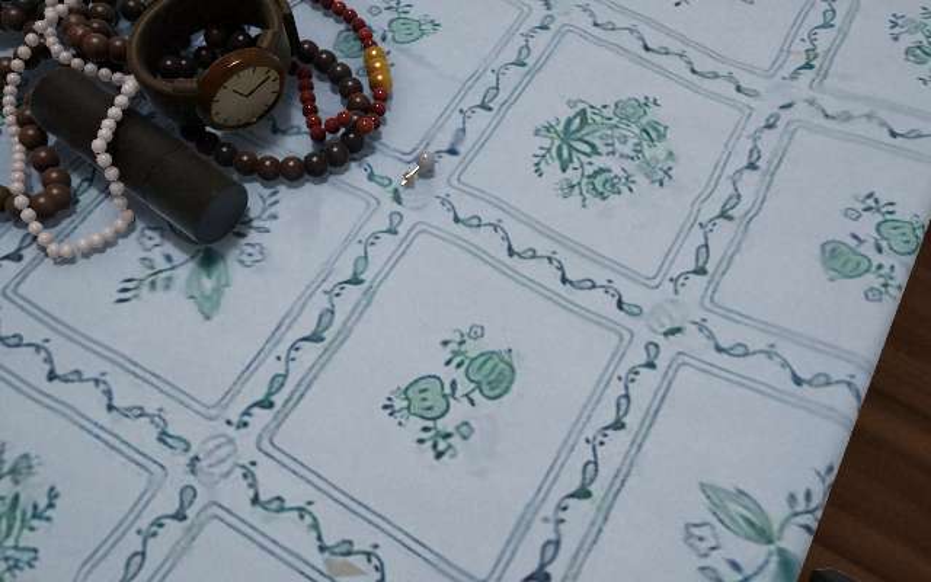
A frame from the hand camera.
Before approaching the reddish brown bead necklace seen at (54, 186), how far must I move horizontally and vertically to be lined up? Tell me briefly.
Slide 112 mm to the left and 19 mm up.
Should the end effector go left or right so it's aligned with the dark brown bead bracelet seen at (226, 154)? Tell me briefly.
Should be left.
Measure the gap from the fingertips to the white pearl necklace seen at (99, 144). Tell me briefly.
Close to 182 mm.
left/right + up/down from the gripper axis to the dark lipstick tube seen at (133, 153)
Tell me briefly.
You'd move 86 mm to the left and 30 mm up.
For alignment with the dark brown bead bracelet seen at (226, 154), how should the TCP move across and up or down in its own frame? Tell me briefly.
Move 64 mm to the left and 26 mm up.
